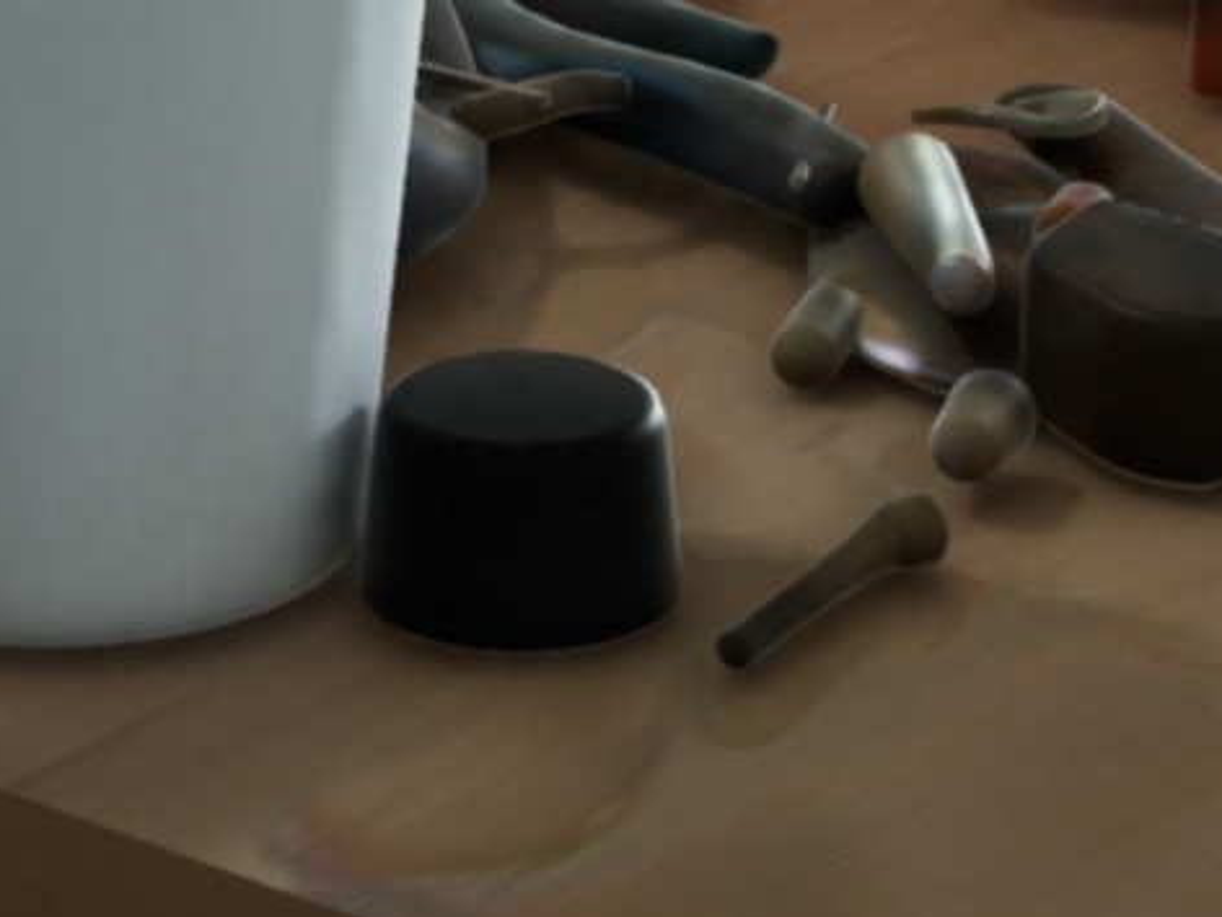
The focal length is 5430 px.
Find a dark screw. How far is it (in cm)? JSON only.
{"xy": [845, 568], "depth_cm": 48.6}
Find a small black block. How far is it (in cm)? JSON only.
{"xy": [1099, 286], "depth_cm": 51.4}
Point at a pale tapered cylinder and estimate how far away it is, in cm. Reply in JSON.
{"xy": [930, 211], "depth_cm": 54.5}
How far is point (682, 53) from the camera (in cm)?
60.6
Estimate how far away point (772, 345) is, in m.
0.54
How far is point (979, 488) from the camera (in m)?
0.52
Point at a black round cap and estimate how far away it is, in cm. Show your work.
Pixel: (532, 560)
Endpoints: (365, 501), (675, 501)
Apparent size = 675 − 365 = 310 px
Actual size ≈ 2.8 cm
Distance = focal length × actual size / apparent size = 5430 × 2.8 / 310 = 49.0 cm
